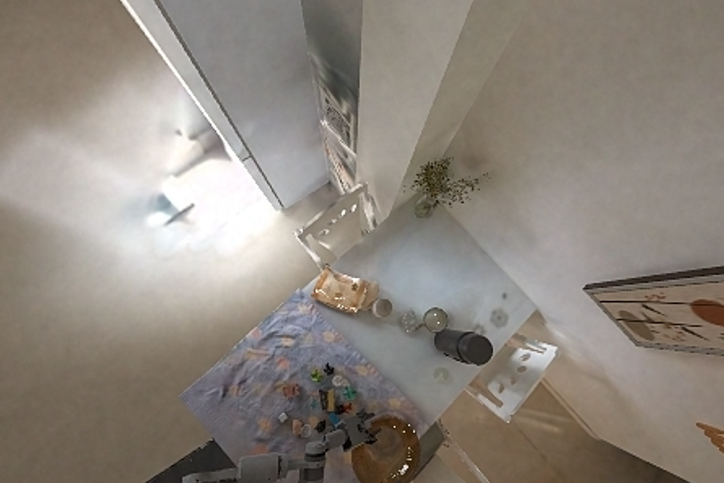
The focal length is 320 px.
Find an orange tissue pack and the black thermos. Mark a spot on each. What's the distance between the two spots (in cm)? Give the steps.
Orange tissue pack: at (342, 296), depth ≈ 135.8 cm
Black thermos: at (443, 340), depth ≈ 129.1 cm
Gap across the image ≈ 44.9 cm
Depth gap = 135.8 - 129.1 = 6.7 cm
Distance = √(gap across the image² + depth gap²) = √(44.9² + 6.7²) = 45.4 cm
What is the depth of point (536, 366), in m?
1.35
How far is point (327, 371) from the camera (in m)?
1.32
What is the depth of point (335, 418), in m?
1.30
